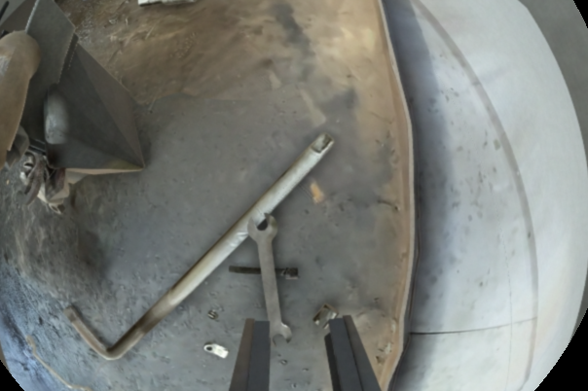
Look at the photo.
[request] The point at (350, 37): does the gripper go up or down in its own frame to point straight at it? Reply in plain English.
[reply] In the tool frame, the vertical direction toward the point at (350, 37) is up.
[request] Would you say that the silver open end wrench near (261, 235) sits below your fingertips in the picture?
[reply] No.
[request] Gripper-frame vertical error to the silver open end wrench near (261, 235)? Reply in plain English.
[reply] Approximately 2.3 centimeters up.
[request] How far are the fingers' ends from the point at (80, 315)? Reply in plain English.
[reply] 22.2 centimeters away.
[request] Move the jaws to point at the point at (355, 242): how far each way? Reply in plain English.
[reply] 5.0 centimeters to the right and 0.7 centimeters up in the gripper frame.
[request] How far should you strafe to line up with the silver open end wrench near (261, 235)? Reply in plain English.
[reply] About 2.2 centimeters to the left.
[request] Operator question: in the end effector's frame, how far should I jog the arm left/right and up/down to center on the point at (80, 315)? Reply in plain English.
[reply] The in-plane displacement from the gripper axis to the point at (80, 315) amounts to 21.0 centimeters to the left and 7.1 centimeters down.
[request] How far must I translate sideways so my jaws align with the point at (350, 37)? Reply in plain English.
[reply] Roughly 6.6 centimeters to the right.
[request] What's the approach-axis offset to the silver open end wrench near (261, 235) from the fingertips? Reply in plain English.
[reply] 6.2 centimeters along the approach axis.
